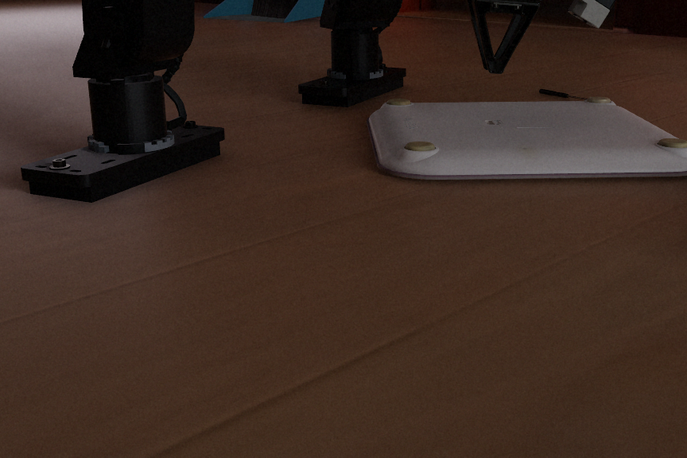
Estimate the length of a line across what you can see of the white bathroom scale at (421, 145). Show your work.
Actual span ≈ 28.5 cm
Edge pixels: (370, 139), (675, 137)
Apparent span = √((675 − 370)² + (139 − 137)²) = 305 px
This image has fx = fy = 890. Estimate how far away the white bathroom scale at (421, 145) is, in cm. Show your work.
Depth = focal length × actual span / apparent span = 890 × 28.5 / 305 = 83.2 cm
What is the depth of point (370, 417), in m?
0.382
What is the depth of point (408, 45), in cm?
173.9
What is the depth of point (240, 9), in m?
2.444
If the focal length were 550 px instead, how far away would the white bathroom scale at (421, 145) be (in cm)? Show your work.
Depth = focal length × actual span / apparent span = 550 × 28.5 / 305 = 51.4 cm
